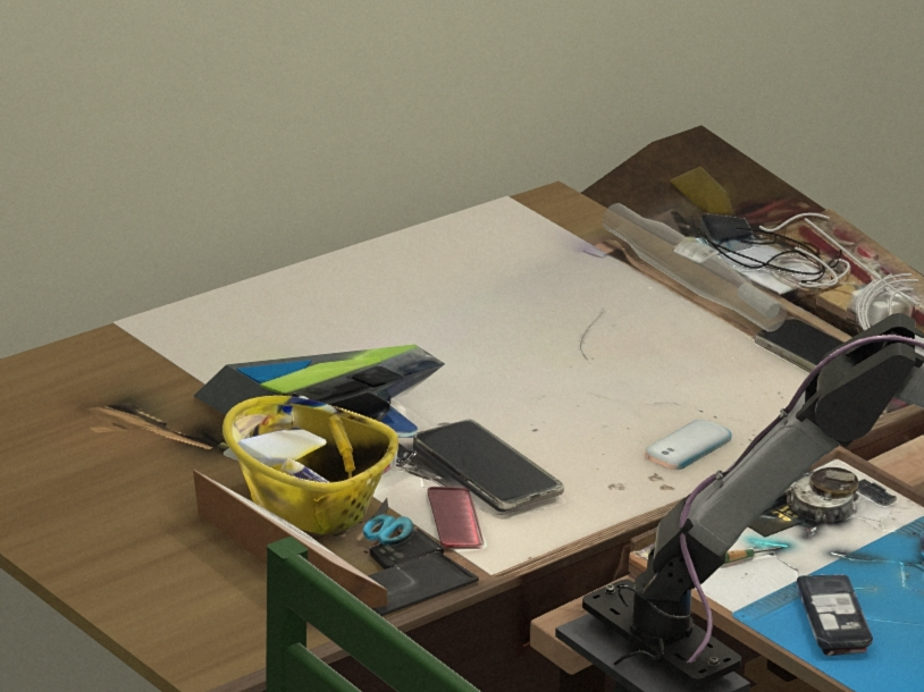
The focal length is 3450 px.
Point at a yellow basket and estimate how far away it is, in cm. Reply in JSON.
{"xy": [335, 466], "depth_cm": 401.5}
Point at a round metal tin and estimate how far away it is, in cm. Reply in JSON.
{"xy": [819, 506], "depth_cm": 405.8}
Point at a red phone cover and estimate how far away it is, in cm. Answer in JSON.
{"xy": [447, 517], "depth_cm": 398.9}
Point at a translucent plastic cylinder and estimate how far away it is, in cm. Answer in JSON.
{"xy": [658, 250], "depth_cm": 454.7}
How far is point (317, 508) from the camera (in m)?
3.92
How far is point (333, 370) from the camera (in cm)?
408.4
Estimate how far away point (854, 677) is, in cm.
379.0
